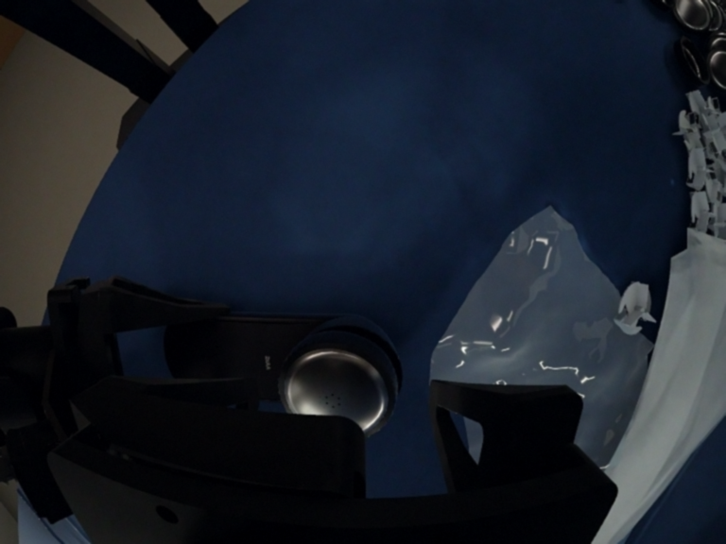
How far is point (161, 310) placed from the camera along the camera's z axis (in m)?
0.138

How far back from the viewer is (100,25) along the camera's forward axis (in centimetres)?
18.1

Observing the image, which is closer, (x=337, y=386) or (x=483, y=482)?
(x=483, y=482)

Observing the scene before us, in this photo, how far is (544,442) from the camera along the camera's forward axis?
6.1 cm

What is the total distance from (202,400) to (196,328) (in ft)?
0.324

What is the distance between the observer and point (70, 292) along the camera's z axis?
10.3 centimetres

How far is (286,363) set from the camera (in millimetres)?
140

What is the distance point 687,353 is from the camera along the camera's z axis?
6.17 inches

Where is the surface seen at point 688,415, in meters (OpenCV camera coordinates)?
(0.280, 0.123, 0.154)

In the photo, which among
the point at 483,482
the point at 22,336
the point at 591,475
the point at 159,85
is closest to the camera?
the point at 591,475

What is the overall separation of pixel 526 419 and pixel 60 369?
18.0cm

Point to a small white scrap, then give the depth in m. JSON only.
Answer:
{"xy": [634, 292], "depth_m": 0.187}

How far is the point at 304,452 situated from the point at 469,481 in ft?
0.256

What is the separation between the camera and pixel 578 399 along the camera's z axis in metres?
0.060

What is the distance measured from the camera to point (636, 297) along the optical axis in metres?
0.187

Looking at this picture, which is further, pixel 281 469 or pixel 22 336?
pixel 22 336

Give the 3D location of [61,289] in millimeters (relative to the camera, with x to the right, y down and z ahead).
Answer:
(-137, 8, 101)

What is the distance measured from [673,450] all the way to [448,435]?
0.263m
